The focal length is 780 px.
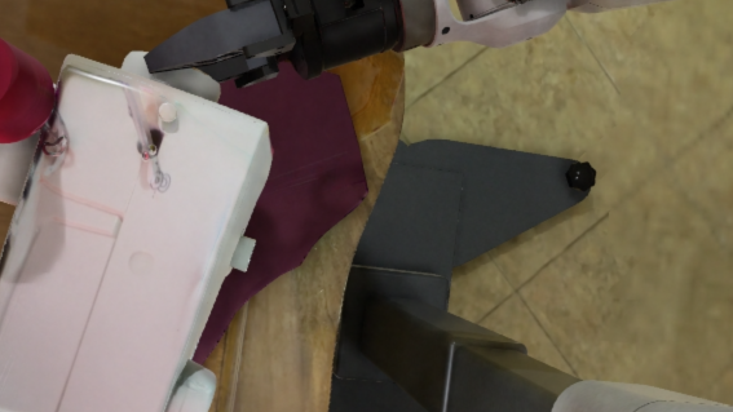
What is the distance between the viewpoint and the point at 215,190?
0.471m

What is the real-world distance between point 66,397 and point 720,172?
1736mm

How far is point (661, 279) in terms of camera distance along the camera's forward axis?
1.817 m

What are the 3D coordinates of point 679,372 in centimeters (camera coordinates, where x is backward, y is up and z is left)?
(-182.8, -38.4, -72.2)

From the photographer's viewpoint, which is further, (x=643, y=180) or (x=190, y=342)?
(x=643, y=180)

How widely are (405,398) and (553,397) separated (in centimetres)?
88.0

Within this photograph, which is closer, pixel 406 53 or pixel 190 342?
pixel 190 342

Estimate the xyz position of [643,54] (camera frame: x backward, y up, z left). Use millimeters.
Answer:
(-1804, 350, -640)

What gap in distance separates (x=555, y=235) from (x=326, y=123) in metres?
1.069

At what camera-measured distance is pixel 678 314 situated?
1.827 meters

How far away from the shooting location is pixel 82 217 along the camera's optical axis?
1.476ft

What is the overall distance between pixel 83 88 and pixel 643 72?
62.61 inches

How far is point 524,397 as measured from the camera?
83.7 cm

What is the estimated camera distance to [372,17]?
51.2 centimetres

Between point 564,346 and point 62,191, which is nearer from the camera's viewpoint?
point 62,191

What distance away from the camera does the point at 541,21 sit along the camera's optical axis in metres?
0.539

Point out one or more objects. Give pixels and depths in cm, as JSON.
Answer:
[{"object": "white sewing machine", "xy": [89, 315], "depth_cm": 45.0}]

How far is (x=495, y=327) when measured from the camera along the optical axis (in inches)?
68.14
